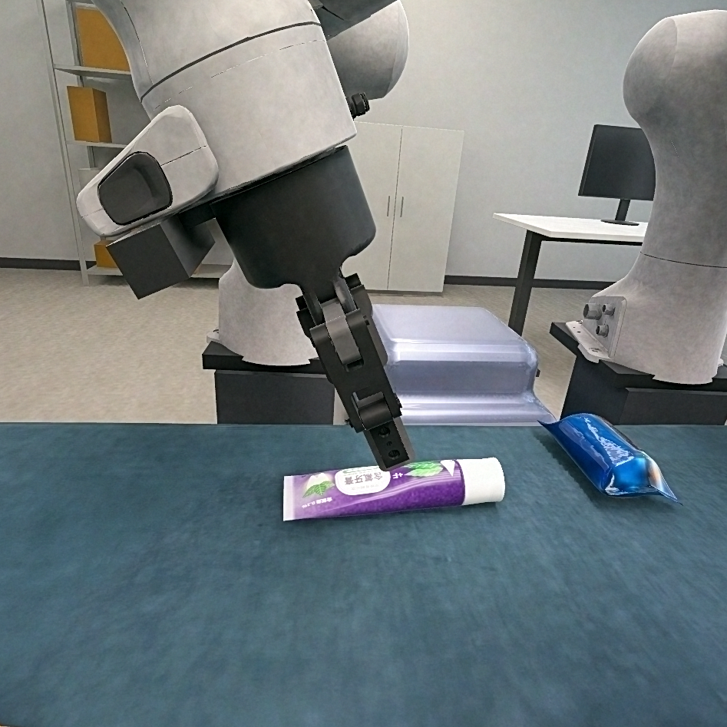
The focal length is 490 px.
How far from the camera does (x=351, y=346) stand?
0.709 ft

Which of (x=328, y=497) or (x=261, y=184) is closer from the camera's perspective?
(x=261, y=184)

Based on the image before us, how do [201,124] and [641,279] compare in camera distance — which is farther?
[641,279]

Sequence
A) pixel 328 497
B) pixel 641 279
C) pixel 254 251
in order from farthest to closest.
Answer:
pixel 641 279 > pixel 328 497 > pixel 254 251

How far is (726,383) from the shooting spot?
0.61 meters

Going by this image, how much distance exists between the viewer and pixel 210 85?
0.19m

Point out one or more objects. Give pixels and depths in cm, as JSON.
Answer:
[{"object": "blue snack packet", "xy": [636, 474], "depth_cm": 37.3}, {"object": "toothpaste tube", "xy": [413, 494], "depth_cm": 34.7}]

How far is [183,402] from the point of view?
79.74 inches

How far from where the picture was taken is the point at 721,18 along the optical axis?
0.48 m

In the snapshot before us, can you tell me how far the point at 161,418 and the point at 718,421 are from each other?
1783 mm

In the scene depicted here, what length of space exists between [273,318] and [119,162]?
0.34 metres

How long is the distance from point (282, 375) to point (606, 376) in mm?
407

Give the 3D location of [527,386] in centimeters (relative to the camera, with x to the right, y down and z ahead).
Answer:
(21.7, 3.1, 64.4)

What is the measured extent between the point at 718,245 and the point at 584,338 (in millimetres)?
200

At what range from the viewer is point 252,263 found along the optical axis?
23.8 cm

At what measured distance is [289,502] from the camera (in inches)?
13.73

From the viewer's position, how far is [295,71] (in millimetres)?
199

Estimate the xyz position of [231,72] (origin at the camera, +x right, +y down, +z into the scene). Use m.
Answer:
(-0.051, -0.111, 0.190)
